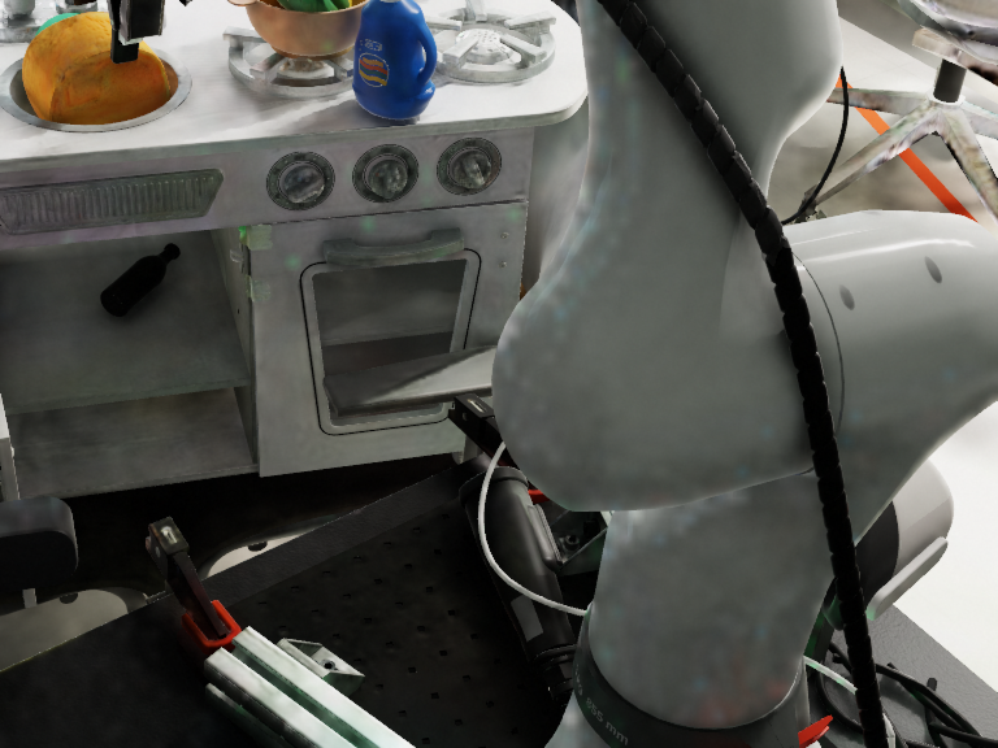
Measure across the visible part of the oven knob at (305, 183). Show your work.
Actual size ~ 3.3 cm
Edge pixels: (284, 183), (323, 183)
Size in pixels = 323 - 284 = 39 px
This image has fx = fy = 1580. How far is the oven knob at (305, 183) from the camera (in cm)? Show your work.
Depth = focal length * actual size / size in pixels = 1580 * 3.3 / 39 = 133.7 cm
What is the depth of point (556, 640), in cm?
100.6
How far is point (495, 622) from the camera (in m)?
1.07
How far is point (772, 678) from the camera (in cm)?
77.1
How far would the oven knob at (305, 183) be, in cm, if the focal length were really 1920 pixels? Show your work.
Depth = focal length * actual size / size in pixels = 1920 * 3.3 / 39 = 162.5 cm
